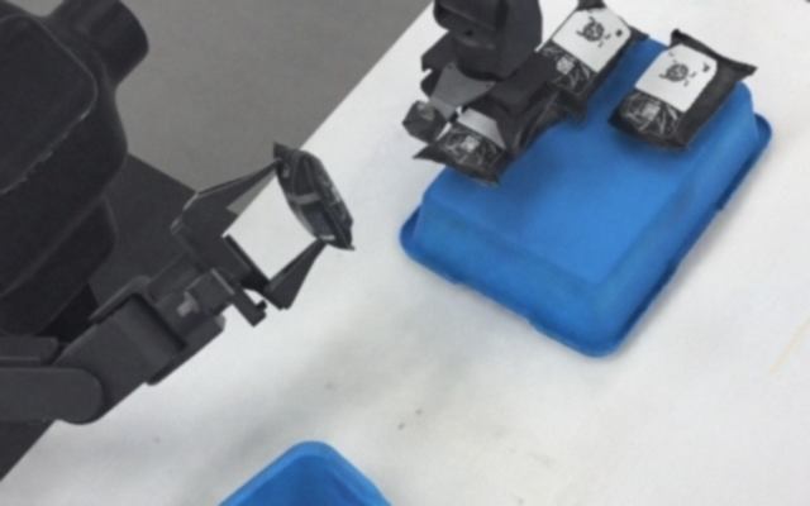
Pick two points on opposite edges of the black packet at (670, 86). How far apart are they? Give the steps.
True size ≈ 7.3 cm
Opposite edges: (648, 69), (712, 117)
Size in the image = √((712 − 648)² + (117 − 69)²) = 80 px
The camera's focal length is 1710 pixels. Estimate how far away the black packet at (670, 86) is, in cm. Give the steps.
Depth = focal length × true size ÷ size in the image = 1710 × 7.3 ÷ 80 = 156.0 cm
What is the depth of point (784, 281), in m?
1.563
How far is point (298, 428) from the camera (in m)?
1.512
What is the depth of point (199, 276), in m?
1.309
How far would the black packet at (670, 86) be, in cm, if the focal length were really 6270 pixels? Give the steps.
Depth = focal length × true size ÷ size in the image = 6270 × 7.3 ÷ 80 = 572.1 cm
